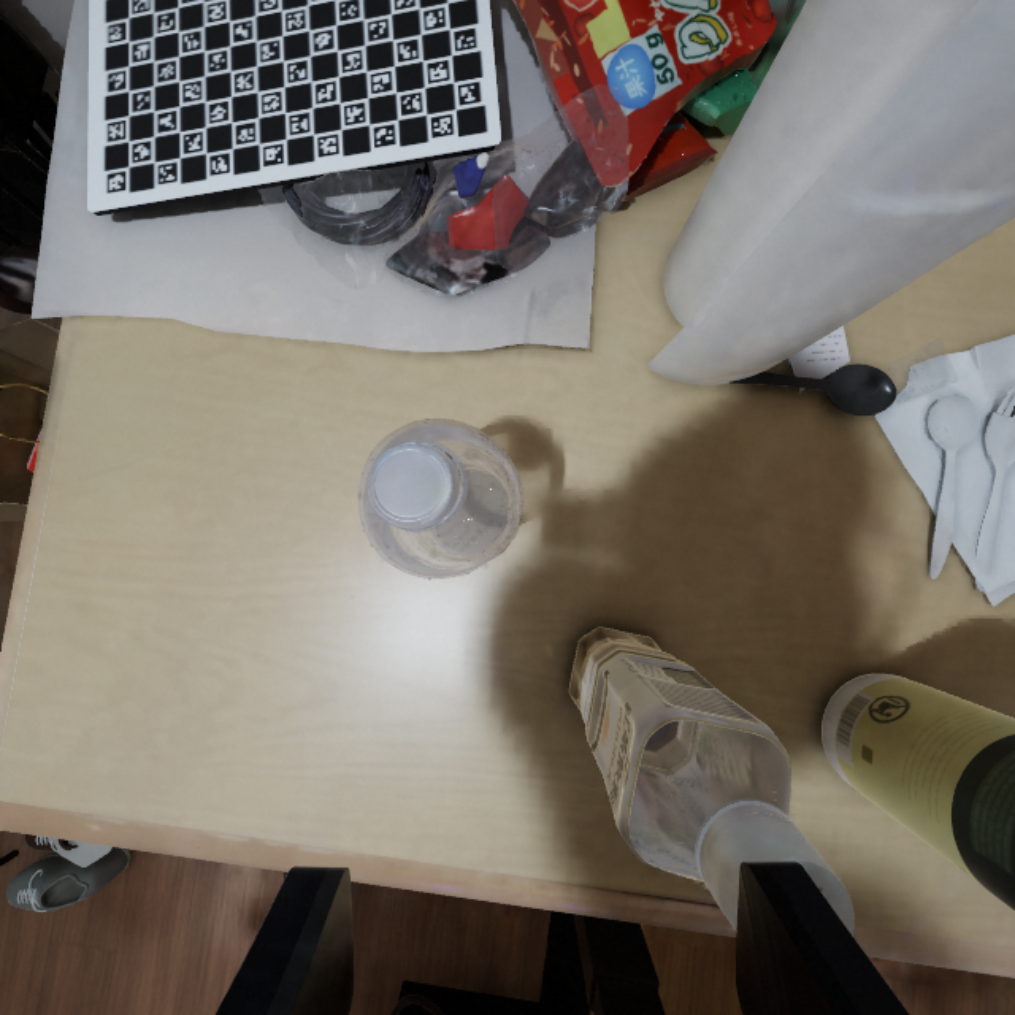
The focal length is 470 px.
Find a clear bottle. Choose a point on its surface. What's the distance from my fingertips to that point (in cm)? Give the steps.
Where the fingertips would meet: pixel (543, 904), depth ≈ 6.8 cm
Clear bottle: pixel (643, 736), depth ≈ 17.5 cm
Ahead = object depth - fingertip depth = 17.5 - 6.8 = 10.7 cm
Right of the fingertips ≈ 4.5 cm
Down from the fingertips ≈ 2.8 cm
Distance = sqrt(ahead^2 + right^2 + down^2) = sqrt(10.7^2 + 4.5^2 + 2.8^2) = 11.9 cm
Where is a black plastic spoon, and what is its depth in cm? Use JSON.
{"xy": [874, 387], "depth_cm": 34.1}
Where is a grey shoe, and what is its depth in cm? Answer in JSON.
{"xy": [35, 885], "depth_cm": 99.3}
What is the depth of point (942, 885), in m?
0.324
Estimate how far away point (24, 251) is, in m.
1.022
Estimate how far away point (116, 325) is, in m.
0.357
